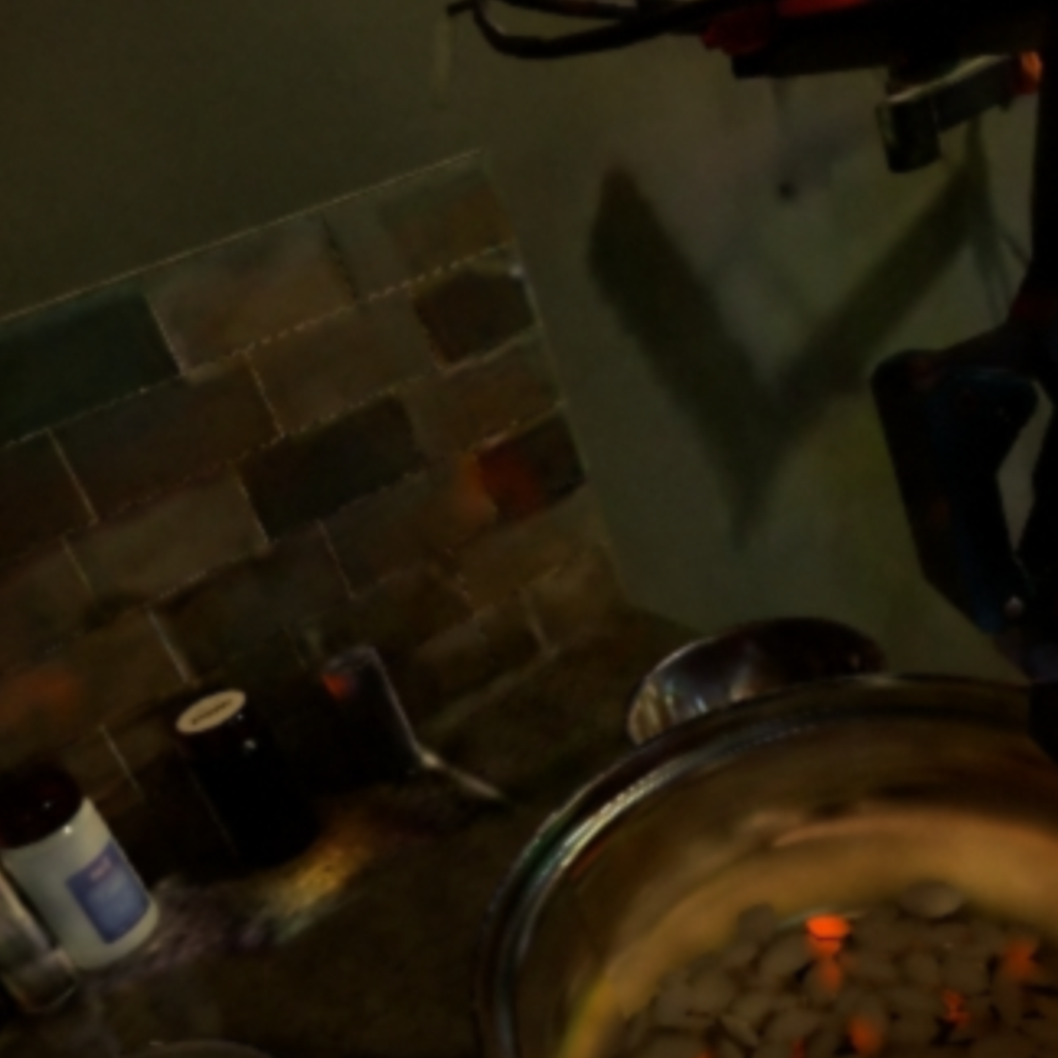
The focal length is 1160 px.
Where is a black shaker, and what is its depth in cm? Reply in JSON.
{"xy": [259, 785], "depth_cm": 59.5}
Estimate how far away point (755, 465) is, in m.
0.829
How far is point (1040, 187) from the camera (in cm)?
22.9
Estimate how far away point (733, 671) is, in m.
0.596
